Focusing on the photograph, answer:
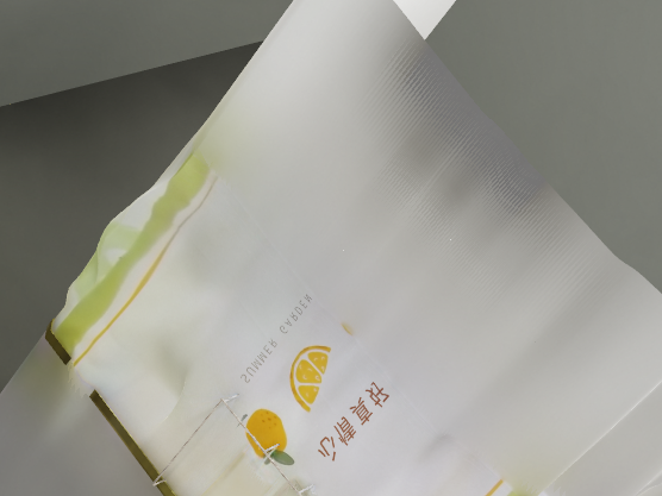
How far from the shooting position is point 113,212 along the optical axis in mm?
6344

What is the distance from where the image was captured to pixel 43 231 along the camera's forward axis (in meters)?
6.133

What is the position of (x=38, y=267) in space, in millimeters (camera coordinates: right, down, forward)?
(-748, 49, 6029)

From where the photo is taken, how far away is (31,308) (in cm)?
590.9

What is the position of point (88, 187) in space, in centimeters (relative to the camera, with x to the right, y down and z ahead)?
(-65.3, -16.4, 635.7)

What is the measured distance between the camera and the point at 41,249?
608.1 centimetres

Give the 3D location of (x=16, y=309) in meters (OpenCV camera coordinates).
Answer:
(-0.785, 0.154, 5.875)

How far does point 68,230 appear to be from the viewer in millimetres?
6191

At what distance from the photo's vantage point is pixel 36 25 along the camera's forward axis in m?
6.139

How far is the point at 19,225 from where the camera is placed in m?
6.098

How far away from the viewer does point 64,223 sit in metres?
6.203

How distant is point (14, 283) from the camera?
19.480ft
